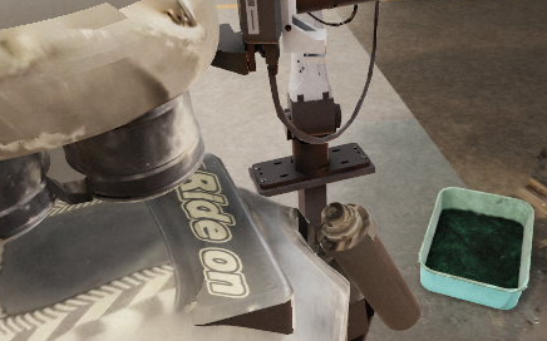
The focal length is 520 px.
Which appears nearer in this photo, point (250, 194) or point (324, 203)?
point (250, 194)

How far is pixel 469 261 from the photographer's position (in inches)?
67.88

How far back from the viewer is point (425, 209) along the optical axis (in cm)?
196.3

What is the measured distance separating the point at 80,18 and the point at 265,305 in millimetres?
237

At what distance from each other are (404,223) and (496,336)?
53.5cm

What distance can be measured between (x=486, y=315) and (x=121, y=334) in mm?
1428

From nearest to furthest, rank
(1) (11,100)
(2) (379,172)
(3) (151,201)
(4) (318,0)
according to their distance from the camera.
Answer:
1. (1) (11,100)
2. (4) (318,0)
3. (3) (151,201)
4. (2) (379,172)

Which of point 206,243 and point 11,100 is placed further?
point 206,243

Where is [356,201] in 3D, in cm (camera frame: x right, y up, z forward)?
(32.9, -12.1, 203.9)

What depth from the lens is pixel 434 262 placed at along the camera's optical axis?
5.683 ft

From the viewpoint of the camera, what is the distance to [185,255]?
417mm

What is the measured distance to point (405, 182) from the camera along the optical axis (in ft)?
6.935

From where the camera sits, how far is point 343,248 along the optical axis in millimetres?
512

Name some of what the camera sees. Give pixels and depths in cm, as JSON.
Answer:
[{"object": "stepped metal cylinder", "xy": [333, 233], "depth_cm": 51.6}, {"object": "teal tray", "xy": [462, 225], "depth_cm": 187.2}]

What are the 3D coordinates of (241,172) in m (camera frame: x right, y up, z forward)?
(-0.139, -0.008, 2.263)

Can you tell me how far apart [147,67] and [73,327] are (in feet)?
0.649

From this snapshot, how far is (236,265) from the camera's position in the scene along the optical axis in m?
0.418

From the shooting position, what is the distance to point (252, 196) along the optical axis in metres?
0.539
